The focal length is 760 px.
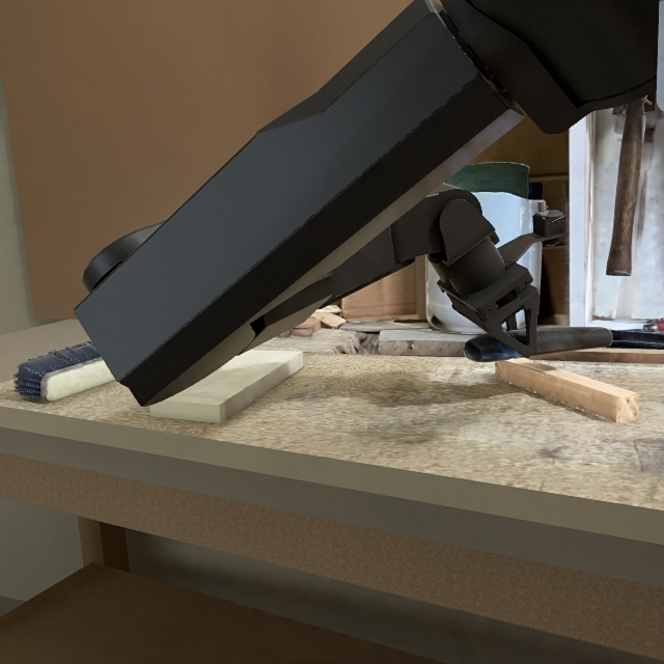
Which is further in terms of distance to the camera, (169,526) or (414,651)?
(414,651)

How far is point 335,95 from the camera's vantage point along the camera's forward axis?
0.45 meters

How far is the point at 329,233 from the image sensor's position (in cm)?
47.0

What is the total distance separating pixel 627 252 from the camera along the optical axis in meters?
1.07

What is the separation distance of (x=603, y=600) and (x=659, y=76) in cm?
54.3

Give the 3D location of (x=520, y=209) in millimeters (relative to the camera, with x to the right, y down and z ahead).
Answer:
(280, -183, 1130)

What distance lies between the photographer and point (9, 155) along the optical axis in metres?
1.67

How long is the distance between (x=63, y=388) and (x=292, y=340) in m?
0.38

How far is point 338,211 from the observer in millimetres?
459

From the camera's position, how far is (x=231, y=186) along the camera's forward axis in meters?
0.48

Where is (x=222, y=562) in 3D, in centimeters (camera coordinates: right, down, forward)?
(-24.2, 51.0, 168.0)

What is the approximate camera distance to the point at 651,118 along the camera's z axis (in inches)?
45.06

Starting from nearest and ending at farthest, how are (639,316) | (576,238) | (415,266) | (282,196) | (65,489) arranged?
1. (282,196)
2. (65,489)
3. (576,238)
4. (639,316)
5. (415,266)

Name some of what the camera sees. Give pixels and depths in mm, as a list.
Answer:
- bristle brush (51,377): 913 mm
- pale wooden stick (568,393): 804 mm
- hanging hammer handle (621,204): 1077 mm
- grey utility knife (570,338): 817 mm

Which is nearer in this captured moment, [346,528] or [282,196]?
[282,196]

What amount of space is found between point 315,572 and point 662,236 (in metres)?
0.75

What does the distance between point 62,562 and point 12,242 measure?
786 millimetres

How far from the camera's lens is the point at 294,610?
64.31 inches
